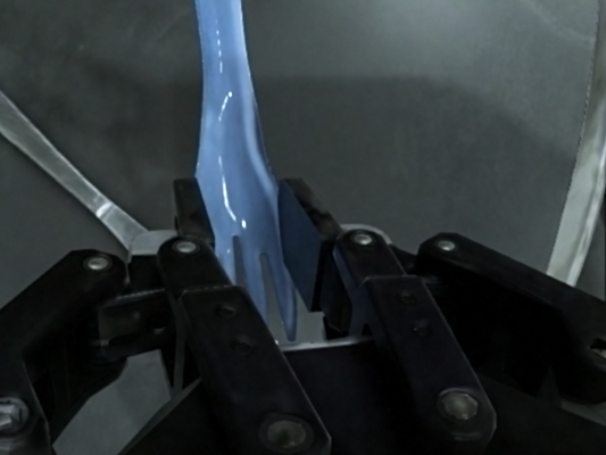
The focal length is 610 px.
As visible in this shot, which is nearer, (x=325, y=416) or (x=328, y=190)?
(x=325, y=416)

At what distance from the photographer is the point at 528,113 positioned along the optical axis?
0.286 m

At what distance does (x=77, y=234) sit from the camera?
285 mm

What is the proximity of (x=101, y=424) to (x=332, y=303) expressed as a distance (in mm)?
189

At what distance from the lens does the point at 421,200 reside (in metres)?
0.284

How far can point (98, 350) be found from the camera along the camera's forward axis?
116mm

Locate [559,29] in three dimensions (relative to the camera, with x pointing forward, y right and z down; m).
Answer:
(0.289, 0.139, -0.093)

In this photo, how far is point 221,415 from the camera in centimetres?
8.1

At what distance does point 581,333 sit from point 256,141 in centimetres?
10.7

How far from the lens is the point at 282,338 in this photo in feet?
0.919

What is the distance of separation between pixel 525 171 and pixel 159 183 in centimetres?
17.8

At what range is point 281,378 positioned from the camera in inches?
3.34

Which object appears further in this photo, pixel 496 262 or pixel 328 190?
pixel 328 190

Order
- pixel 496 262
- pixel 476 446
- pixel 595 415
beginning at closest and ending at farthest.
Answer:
1. pixel 476 446
2. pixel 595 415
3. pixel 496 262

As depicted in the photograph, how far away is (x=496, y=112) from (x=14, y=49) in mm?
257

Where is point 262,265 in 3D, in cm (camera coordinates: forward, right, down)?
(28.3, -1.9, 1.8)

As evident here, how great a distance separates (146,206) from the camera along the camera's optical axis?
28.6 centimetres

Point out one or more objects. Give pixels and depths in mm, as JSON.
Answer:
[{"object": "blue plastic fork", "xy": [224, 135], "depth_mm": 177}, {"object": "silver knife", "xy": [16, 133], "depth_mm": 285}]
